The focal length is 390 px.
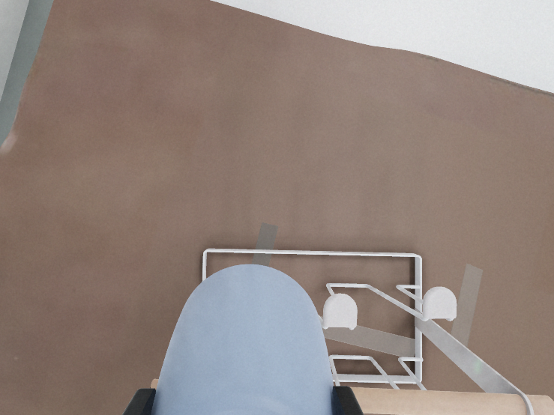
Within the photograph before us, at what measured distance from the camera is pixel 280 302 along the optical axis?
0.171 m

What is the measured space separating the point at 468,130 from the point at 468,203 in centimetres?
8.0

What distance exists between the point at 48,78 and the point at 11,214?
15.5 centimetres

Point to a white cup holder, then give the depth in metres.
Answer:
(506, 398), 0.261 metres

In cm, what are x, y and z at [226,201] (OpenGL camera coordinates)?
(-5.6, 0.8, -42.8)

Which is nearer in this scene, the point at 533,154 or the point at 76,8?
the point at 76,8

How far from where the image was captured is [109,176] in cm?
42.0

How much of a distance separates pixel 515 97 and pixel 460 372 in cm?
30.7

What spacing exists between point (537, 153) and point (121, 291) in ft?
1.573

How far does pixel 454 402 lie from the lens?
257 mm

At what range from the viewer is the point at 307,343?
0.150 metres

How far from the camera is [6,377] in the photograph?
1.379 ft

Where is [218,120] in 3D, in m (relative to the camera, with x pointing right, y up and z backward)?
(-0.065, 0.096, -0.425)

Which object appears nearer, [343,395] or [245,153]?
[343,395]

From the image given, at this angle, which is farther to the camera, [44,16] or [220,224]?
[44,16]

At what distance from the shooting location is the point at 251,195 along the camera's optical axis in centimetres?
42.9

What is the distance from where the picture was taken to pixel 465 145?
43.9 cm

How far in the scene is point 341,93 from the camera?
0.431 metres
